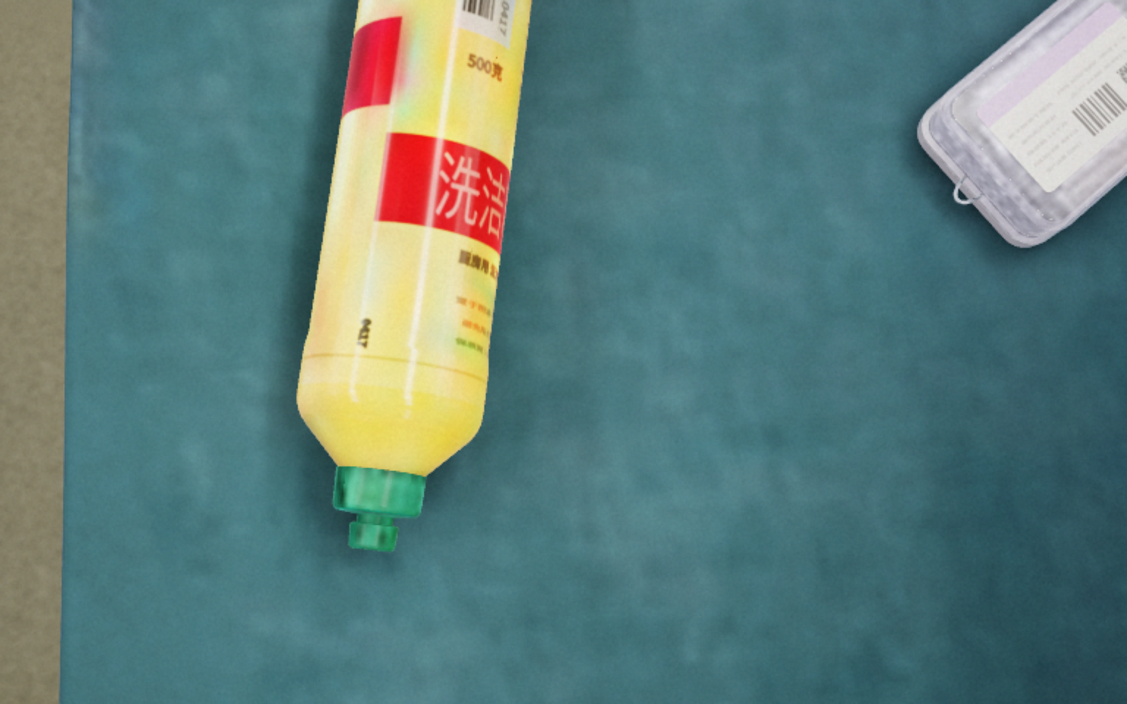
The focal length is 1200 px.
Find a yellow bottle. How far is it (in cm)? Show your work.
Location: (417, 371)
Edge pixels: (325, 220), (501, 241)
Size in the image = √((501 − 325)² + (241 − 220)²) = 177 px
Real size ≈ 5.7 cm
Depth = focal length × real size ÷ size in the image = 1200 × 5.7 ÷ 177 = 38.6 cm
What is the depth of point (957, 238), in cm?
44.6
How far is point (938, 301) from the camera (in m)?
0.441
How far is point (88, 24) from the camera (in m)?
0.440
